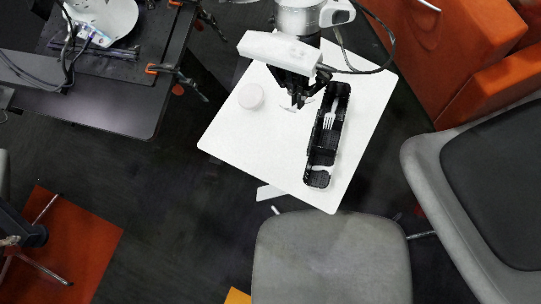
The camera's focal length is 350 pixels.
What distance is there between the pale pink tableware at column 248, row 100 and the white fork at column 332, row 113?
approx. 24.7 centimetres
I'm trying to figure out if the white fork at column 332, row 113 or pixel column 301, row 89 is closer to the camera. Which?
pixel column 301, row 89
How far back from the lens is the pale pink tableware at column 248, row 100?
approx. 95.0 centimetres
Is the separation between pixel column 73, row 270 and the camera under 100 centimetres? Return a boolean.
false
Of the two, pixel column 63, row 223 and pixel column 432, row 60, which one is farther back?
pixel column 63, row 223
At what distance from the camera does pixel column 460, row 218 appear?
approx. 101.4 centimetres
